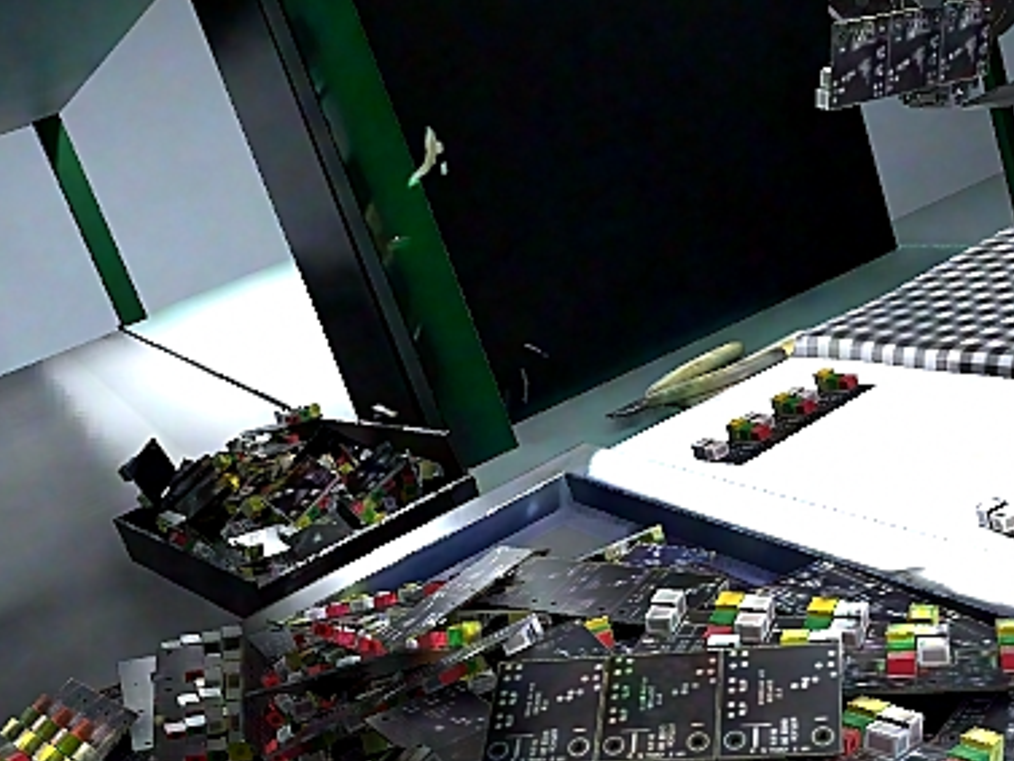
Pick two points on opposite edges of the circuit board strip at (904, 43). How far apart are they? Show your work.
Real size ≈ 4.0 cm
Endpoints: (898, 11), (913, 91)
Size in the image = √((913 - 898)² + (91 - 11)²) = 81 px
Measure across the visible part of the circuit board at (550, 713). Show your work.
Real size ≈ 3.5 cm
Endpoints: (490, 713), (602, 713)
Size in the image = 602 - 490 = 112 px
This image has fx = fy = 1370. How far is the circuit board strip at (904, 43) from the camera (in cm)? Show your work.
Distance = focal length · real size / size in the image = 1370 · 4.0 / 81 = 67.7 cm
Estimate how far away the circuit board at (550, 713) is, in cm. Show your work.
Distance = focal length · real size / size in the image = 1370 · 3.5 / 112 = 42.8 cm
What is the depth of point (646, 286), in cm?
100.3
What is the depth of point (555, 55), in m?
0.95
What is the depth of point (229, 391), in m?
1.57
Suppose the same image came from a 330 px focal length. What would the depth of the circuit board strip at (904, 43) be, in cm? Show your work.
Distance = focal length · real size / size in the image = 330 · 4.0 / 81 = 16.3 cm
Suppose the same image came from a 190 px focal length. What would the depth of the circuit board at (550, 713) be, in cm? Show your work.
Distance = focal length · real size / size in the image = 190 · 3.5 / 112 = 5.9 cm
